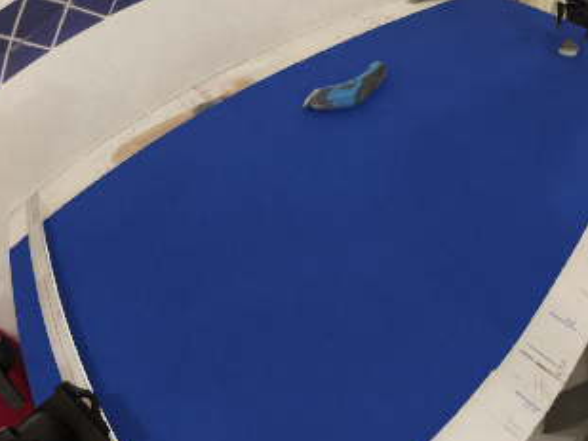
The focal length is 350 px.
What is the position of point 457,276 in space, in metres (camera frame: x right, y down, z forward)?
(0.201, 0.073, 0.401)

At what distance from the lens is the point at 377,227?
470mm

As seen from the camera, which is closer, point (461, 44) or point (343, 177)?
point (343, 177)

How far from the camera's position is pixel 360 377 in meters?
0.356

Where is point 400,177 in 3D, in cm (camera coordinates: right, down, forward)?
(16.1, -6.5, 51.5)

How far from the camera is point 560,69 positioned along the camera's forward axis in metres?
0.634

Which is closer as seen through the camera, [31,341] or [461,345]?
[461,345]

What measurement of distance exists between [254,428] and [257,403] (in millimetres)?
29

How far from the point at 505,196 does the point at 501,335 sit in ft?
0.716

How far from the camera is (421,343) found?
14.32 inches

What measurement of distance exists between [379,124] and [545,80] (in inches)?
17.30

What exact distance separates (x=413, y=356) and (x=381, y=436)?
0.097 metres

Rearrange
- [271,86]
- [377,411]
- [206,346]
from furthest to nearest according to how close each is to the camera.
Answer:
[271,86] > [206,346] > [377,411]

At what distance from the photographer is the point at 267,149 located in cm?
60.9

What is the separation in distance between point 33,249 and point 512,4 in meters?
1.530

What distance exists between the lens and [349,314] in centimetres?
40.4

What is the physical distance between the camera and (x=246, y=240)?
0.498 meters

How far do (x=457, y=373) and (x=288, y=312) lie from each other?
0.688 feet

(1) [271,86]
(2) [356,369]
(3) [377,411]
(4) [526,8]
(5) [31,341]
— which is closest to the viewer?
(3) [377,411]

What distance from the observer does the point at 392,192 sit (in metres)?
0.500

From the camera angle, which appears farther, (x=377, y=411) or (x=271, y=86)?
(x=271, y=86)

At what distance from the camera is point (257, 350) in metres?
0.398

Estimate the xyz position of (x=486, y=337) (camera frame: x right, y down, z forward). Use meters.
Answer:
(0.215, 0.139, 0.347)
